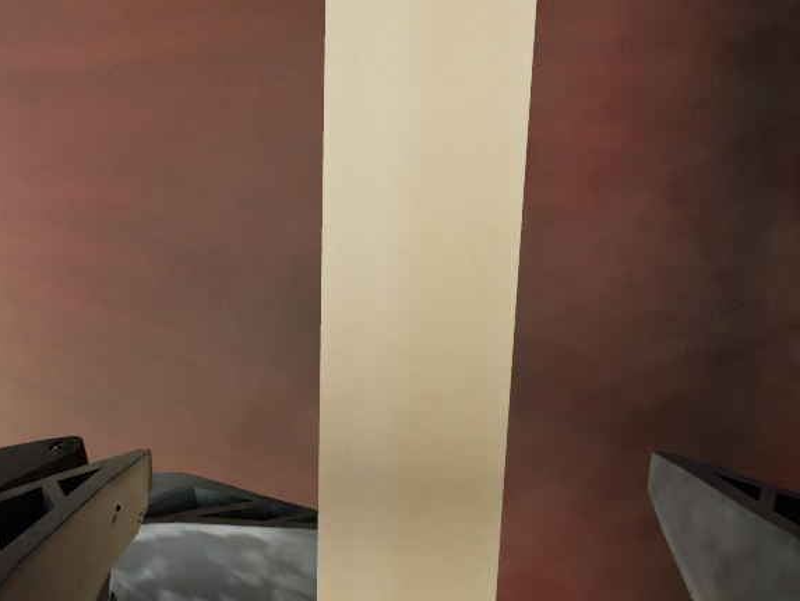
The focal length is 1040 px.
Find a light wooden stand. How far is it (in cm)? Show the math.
Location: (467, 67)
Opposite edges: (322, 263), (517, 266)
Size in the image = sqrt((517 - 322)^2 + (266 - 263)^2) = 195 px
Actual size ≈ 1.9 cm
Depth = focal length * actual size / size in the image = 1040 * 1.9 / 195 = 10.1 cm
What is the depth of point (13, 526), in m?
0.091
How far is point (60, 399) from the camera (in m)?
0.512
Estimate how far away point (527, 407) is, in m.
0.301
